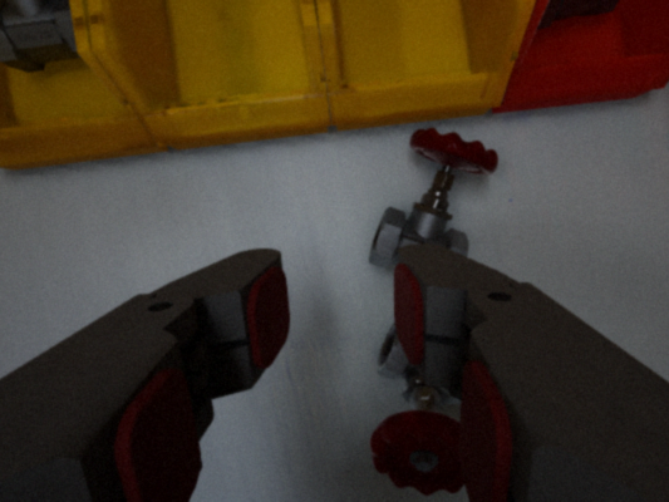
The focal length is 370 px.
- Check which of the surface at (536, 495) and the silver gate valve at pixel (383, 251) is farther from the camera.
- The silver gate valve at pixel (383, 251) is farther.
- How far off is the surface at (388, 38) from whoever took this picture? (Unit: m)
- Depth: 0.278 meters.
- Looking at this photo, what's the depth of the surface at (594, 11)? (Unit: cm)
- The surface at (594, 11) sits about 25.4 centimeters away.
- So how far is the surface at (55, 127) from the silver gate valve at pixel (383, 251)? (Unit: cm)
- Approximately 22.4 centimeters.
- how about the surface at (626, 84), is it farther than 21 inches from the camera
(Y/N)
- N.
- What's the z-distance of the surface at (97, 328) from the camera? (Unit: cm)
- That's 9.1 centimeters.
